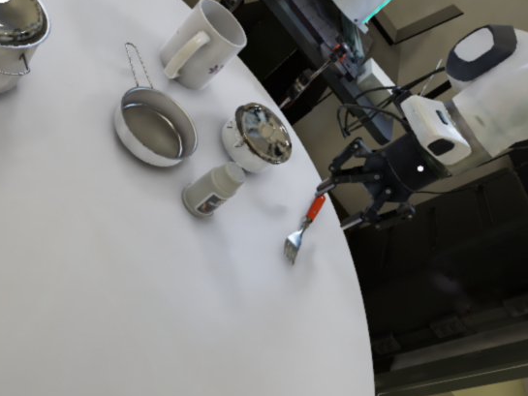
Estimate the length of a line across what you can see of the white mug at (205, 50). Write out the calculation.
Real size ≈ 7.9 cm
Opposite edges: (179, 25), (223, 67)
Apparent size = √((223 − 179)² + (67 − 25)²) = 61 px
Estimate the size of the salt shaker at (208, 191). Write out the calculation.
Real size ≈ 7.9 cm
Opposite edges: (187, 210), (239, 165)
Apparent size = √((239 − 187)² + (210 − 165)²) = 69 px
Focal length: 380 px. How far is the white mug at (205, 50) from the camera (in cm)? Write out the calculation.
Distance from the camera = focal length × real size / apparent size = 380 × 7.9 / 61 = 49.2 cm
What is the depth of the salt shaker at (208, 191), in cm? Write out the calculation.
Distance from the camera = focal length × real size / apparent size = 380 × 7.9 / 69 = 43.5 cm
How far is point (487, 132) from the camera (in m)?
0.424
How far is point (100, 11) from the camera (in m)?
0.496
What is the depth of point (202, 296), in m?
0.389
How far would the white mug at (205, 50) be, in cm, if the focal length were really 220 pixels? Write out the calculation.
Distance from the camera = focal length × real size / apparent size = 220 × 7.9 / 61 = 28.5 cm
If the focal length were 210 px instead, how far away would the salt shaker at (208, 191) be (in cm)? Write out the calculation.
Distance from the camera = focal length × real size / apparent size = 210 × 7.9 / 69 = 24.0 cm
